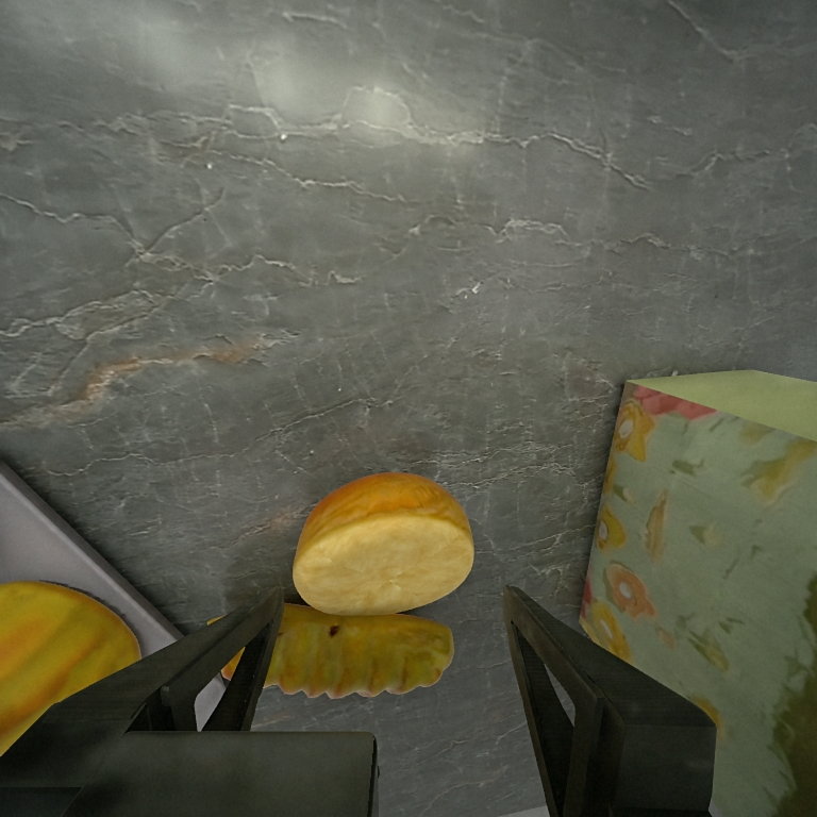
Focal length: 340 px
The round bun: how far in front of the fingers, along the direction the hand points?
14mm.
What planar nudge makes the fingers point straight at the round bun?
11mm to the left, then 13mm up.
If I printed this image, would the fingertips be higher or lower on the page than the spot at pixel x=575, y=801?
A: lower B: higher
B
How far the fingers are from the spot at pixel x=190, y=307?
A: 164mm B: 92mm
A
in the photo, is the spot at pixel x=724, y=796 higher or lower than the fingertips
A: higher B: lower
B
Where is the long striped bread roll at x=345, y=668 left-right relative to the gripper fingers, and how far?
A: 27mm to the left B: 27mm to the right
A
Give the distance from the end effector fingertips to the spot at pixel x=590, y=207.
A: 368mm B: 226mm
B
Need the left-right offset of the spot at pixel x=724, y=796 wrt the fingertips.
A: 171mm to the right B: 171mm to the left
A
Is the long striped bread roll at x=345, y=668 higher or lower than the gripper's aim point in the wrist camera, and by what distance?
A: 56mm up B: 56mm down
B
